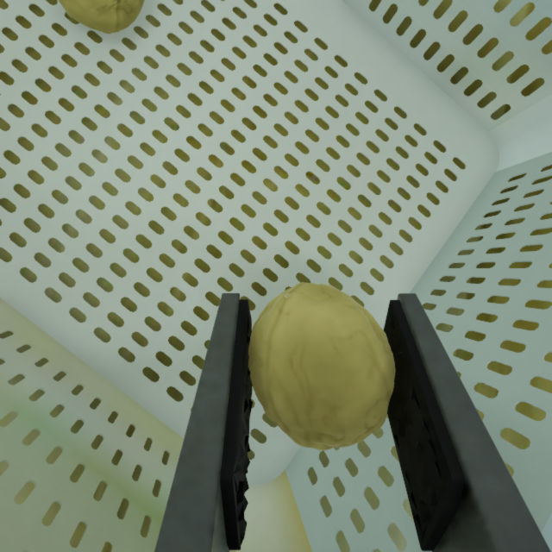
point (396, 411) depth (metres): 0.095
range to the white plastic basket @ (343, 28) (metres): 0.205
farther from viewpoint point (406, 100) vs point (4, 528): point (406, 100)
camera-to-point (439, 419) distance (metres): 0.074
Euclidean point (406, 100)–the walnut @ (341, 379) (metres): 0.168
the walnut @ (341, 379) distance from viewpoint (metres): 0.080
